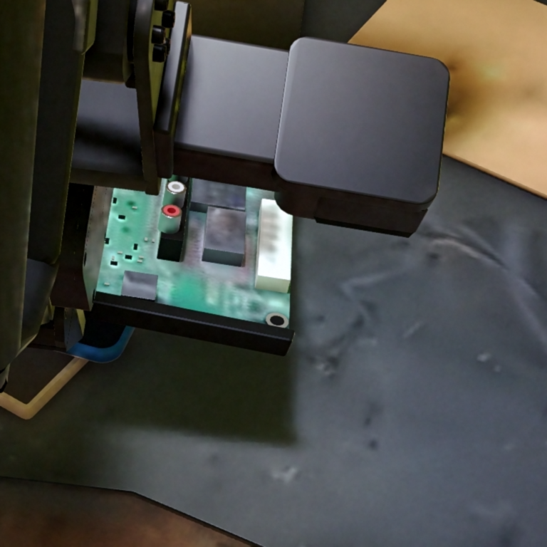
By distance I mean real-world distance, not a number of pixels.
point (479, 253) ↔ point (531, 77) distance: 120mm
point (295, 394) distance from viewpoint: 722mm
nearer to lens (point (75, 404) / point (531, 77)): point (75, 404)
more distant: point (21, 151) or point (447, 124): point (447, 124)
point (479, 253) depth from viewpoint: 785mm
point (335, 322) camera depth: 751mm
